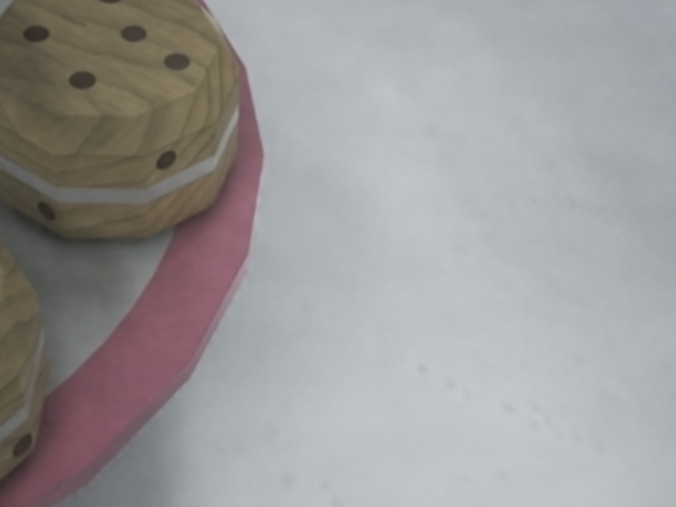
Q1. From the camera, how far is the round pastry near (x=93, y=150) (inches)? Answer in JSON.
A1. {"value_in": 8.5}

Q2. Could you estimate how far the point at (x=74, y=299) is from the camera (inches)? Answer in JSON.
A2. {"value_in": 8.9}

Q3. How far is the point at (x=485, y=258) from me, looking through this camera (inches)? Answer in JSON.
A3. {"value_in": 13.2}

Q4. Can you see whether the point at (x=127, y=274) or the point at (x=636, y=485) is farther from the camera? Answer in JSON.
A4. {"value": "point at (x=636, y=485)"}

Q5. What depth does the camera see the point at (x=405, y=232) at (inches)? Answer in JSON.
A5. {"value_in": 13.3}

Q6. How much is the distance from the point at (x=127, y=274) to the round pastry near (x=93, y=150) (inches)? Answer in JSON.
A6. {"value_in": 1.1}

